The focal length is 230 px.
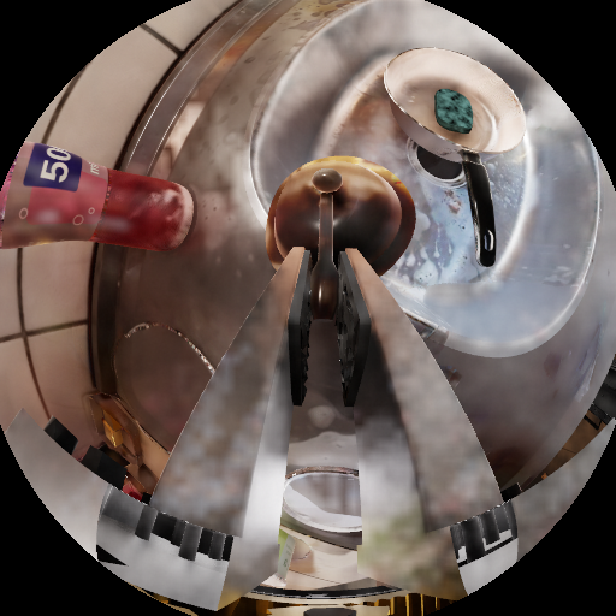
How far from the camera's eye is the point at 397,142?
9.20 inches

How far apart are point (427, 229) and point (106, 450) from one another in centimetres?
64.7

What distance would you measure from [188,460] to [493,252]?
0.240 meters

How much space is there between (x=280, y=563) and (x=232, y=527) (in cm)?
32.9

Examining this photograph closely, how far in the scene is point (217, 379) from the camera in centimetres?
2.4

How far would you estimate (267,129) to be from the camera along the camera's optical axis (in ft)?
0.507

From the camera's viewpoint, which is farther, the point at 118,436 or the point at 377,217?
the point at 118,436

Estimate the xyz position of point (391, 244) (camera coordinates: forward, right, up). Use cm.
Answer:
(8.1, 3.2, 2.4)

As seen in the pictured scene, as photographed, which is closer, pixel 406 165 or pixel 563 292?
pixel 563 292

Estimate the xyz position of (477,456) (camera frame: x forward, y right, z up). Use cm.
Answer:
(1.4, 1.6, -1.4)

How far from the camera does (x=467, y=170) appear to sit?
15.9 centimetres

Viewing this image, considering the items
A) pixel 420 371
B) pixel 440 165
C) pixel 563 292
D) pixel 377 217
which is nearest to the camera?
pixel 420 371

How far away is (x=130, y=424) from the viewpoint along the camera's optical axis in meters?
0.235

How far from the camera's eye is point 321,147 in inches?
9.84

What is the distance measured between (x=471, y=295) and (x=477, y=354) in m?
0.143

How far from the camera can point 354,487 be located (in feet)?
0.528

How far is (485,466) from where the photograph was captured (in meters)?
0.013
